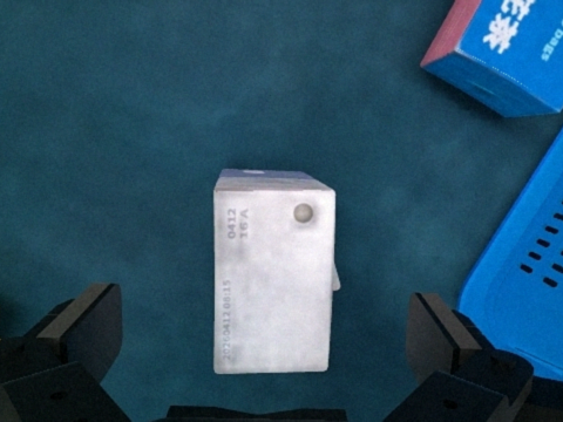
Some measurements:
Is the point at (31, 407) further away from the camera than the blue basket @ (501, 288)? True or false?
False.
Is the point at (458, 410) less than 45 millimeters out from the lens? True or false?
False.
depth from camera for the point at (460, 68)
(Unit: millimetres) Tell me briefly.
The camera is separated from the point at (460, 68) by 213 millimeters.
quick q: the point at (510, 60) farther from cam than the point at (500, 107)? True or false?
False.
what depth is the point at (510, 363) at
(Unit: millimetres) Tell me briefly.
The point at (510, 363) has a depth from the camera of 100 millimeters.
